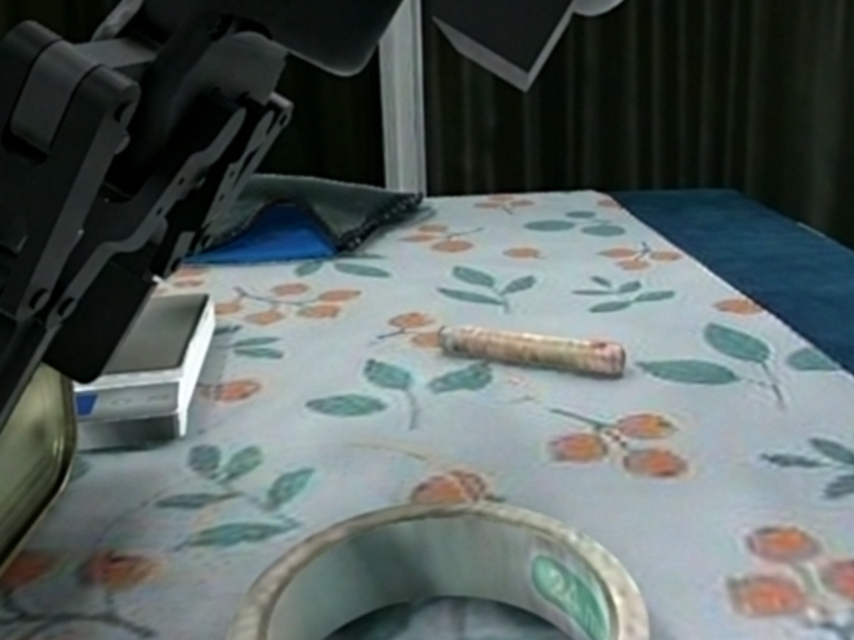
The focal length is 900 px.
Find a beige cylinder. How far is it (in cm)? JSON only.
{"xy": [518, 351], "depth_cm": 40.0}
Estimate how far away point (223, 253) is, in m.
0.571
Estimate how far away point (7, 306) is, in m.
0.189
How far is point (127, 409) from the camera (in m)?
0.335
